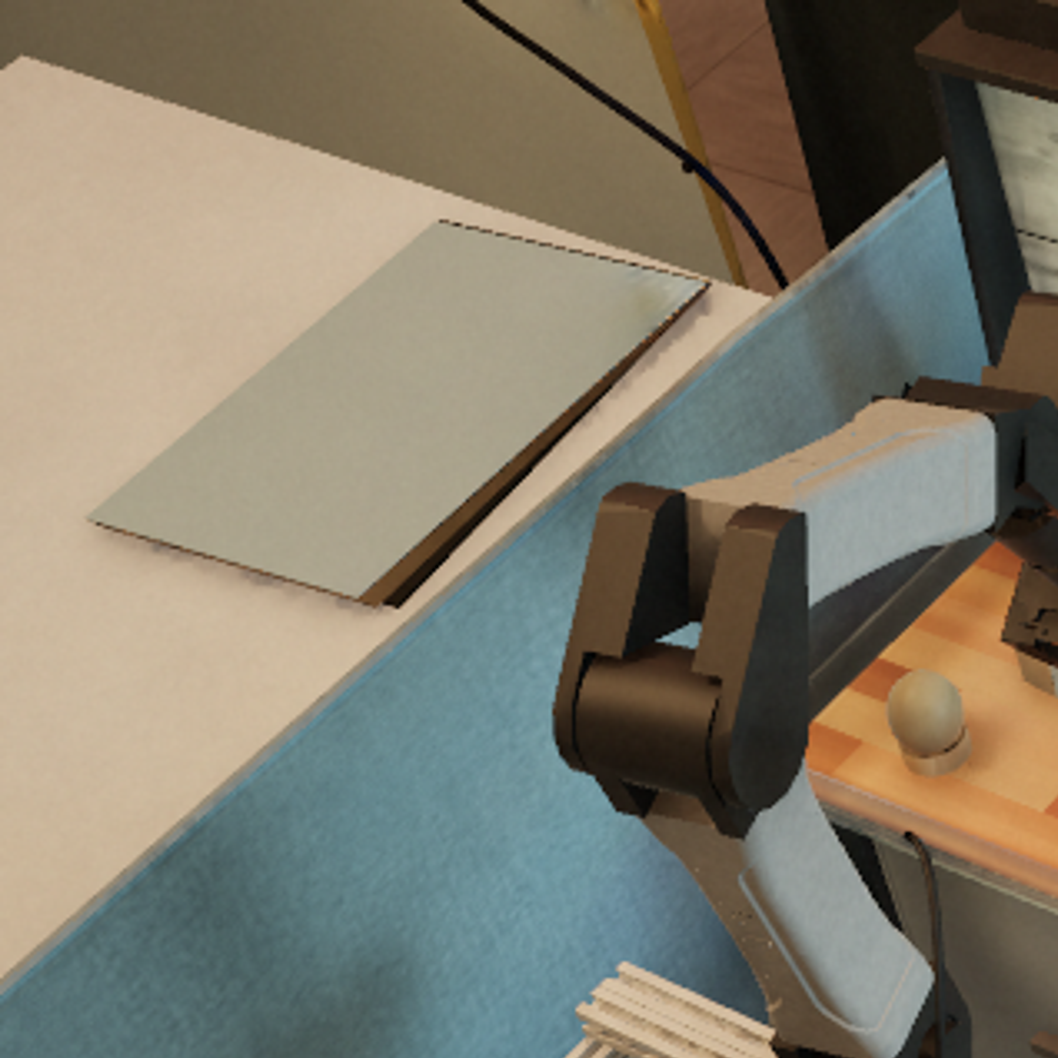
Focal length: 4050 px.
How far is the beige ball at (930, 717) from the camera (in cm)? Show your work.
Real span ≈ 4.6 cm
Endpoints: (895, 682), (954, 741)
Span in the image = √((954 − 895)² + (741 − 682)²) = 83 px
Depth = focal length × real span ÷ span in the image = 4050 × 4.6 ÷ 83 = 224.5 cm
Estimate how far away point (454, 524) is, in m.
2.25
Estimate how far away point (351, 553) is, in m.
2.24
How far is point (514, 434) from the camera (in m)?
2.29
